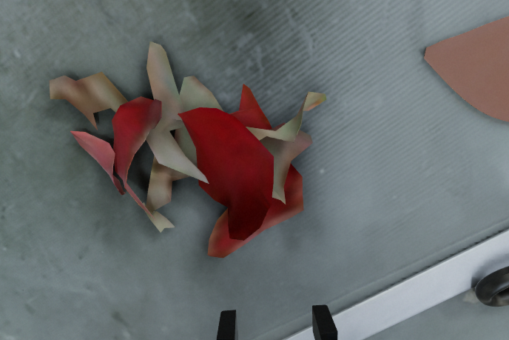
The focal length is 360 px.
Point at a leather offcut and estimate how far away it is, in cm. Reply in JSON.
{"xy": [241, 161], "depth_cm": 18.0}
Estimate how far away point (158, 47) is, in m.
0.176
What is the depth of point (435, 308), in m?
0.233
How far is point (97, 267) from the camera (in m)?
0.217
